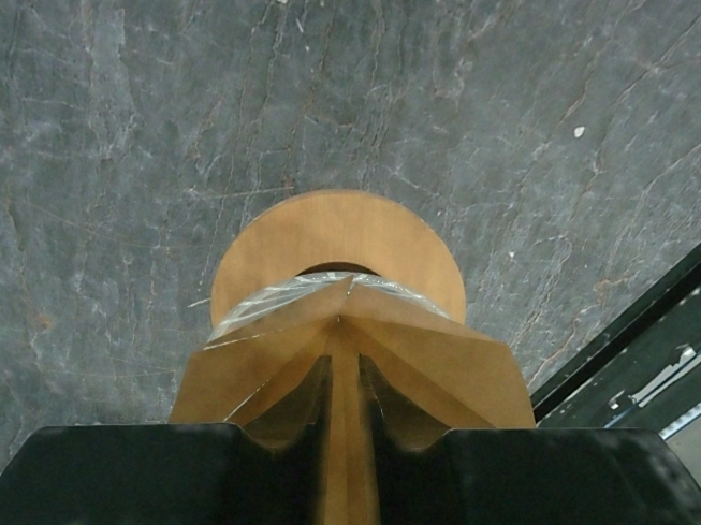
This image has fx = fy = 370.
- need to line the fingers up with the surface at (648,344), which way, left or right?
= right
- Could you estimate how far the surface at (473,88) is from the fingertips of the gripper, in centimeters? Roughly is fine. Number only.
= 23
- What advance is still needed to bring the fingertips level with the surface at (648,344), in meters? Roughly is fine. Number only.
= 0.12
